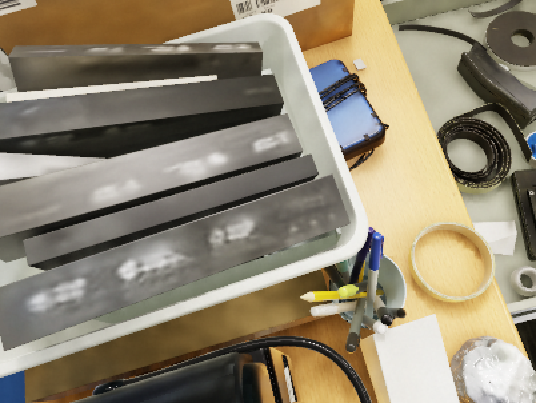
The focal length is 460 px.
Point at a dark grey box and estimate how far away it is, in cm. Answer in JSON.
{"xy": [248, 226], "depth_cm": 36.6}
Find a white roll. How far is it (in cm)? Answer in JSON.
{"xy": [514, 280], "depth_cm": 61.9}
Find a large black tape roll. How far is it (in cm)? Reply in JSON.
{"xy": [532, 59], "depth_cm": 76.1}
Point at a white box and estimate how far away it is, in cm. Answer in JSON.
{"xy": [422, 392], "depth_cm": 34.4}
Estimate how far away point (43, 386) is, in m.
0.436
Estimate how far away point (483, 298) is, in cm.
48.5
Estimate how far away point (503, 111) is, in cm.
72.1
